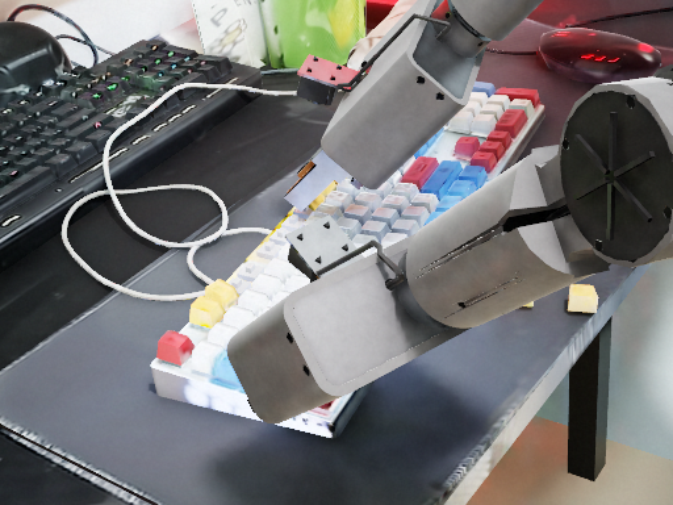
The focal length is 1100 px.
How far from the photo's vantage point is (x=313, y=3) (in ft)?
3.295

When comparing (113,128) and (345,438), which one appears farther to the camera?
(113,128)

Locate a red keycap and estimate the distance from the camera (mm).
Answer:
(171, 347), 631 mm

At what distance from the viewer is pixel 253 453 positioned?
0.599 meters

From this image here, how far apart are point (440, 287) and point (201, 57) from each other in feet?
2.100

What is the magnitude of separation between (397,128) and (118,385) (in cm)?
22.7

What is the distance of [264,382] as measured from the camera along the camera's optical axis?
48.2 centimetres

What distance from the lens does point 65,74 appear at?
97.8 cm

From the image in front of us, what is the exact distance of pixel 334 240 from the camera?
0.542m

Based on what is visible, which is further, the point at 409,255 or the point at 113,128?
the point at 113,128

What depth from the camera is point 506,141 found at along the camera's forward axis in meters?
0.836

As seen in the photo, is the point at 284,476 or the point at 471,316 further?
the point at 284,476

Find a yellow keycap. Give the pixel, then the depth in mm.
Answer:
(203, 313), 659 mm

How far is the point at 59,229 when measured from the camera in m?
0.833

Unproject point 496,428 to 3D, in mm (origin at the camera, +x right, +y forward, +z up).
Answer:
(87, 597, -95)

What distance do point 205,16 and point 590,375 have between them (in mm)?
708

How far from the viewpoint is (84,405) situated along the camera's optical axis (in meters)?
0.648

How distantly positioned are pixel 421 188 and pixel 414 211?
0.106 feet

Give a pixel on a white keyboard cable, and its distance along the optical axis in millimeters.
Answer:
(107,178), 847 millimeters

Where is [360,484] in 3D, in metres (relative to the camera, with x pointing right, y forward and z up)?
(0.013, 0.571, -0.120)
